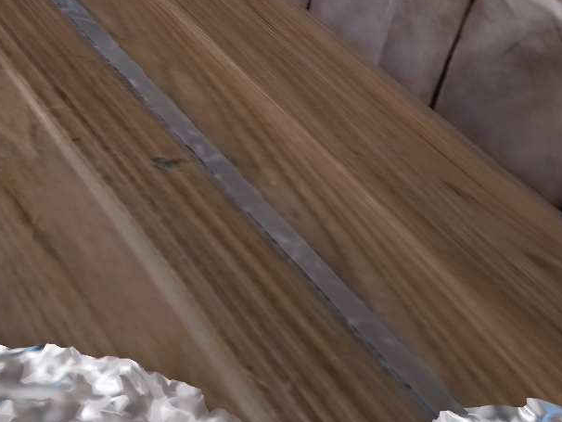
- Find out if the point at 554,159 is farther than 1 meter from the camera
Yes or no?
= No.
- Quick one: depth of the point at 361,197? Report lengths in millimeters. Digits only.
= 458
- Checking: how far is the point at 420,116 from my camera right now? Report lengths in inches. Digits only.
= 24.0
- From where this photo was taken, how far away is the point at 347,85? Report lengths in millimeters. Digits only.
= 613
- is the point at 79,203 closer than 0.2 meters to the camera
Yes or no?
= No.
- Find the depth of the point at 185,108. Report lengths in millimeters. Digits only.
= 482
